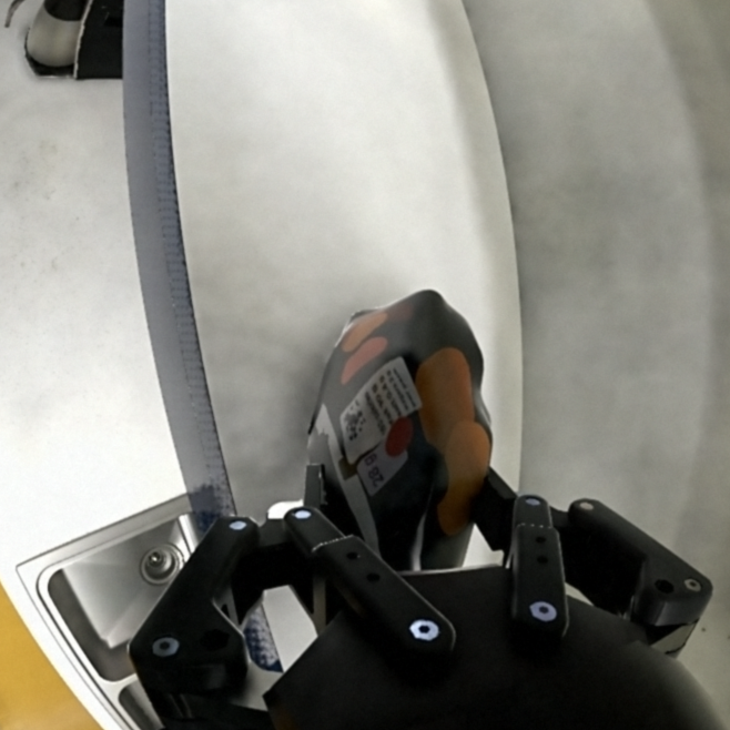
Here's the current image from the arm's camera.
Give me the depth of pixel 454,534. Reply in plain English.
Depth: 5.3 inches.

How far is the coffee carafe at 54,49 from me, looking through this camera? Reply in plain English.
It's 18.0 inches away.

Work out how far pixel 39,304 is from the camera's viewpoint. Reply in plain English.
Somewhere near 22.3 inches.

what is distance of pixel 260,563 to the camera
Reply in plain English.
Roughly 4.0 inches from the viewpoint.

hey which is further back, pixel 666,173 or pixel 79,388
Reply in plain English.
The more distant is pixel 79,388.

